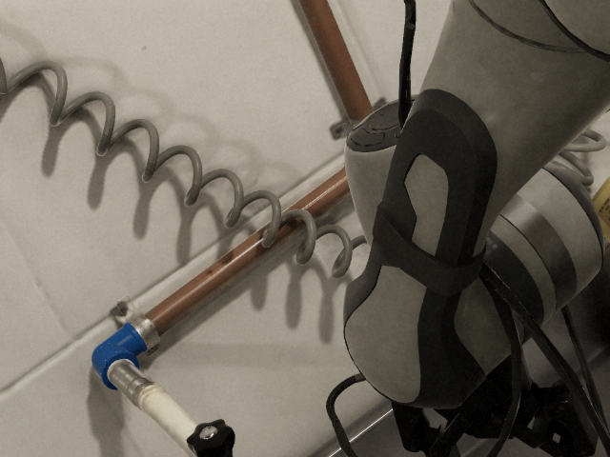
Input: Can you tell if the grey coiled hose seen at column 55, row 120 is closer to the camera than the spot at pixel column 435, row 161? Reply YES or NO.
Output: NO.
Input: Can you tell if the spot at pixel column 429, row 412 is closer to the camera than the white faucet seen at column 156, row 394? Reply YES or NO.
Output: NO.
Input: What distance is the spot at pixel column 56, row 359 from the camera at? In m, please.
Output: 1.38 m.
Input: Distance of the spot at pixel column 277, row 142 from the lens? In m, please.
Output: 1.43 m.
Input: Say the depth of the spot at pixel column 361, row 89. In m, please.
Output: 1.44 m.
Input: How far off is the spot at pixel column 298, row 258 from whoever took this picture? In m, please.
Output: 1.42 m.
